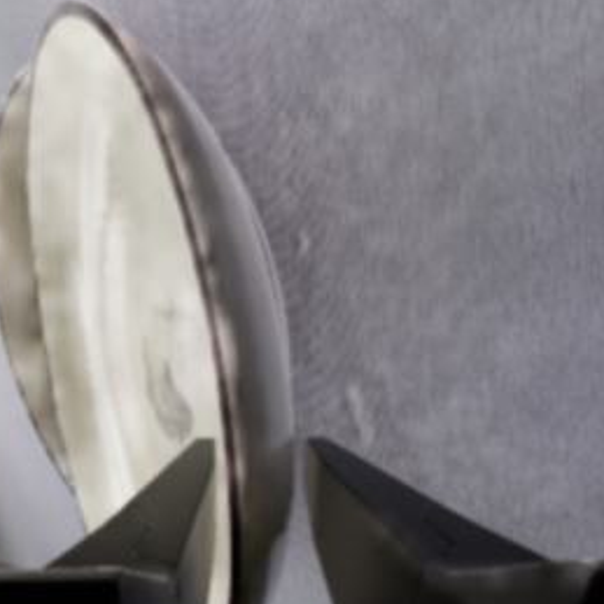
real distance the surface at [253, 169] to the surface at [248, 304] (centimetres):
9.2
3D distance between the surface at [127, 486] and the surface at [43, 495] (centimetres):
18.3
depth order the surface at [253, 169] vs the surface at [404, 588] - farther:
surface at [253, 169]
farther of the surface at [127, 486] and the surface at [43, 495]:
surface at [43, 495]
lens-to-surface at [157, 164] distance (centimetres):
13.9
the surface at [248, 304] depth (from camera) (centimetres):
8.2
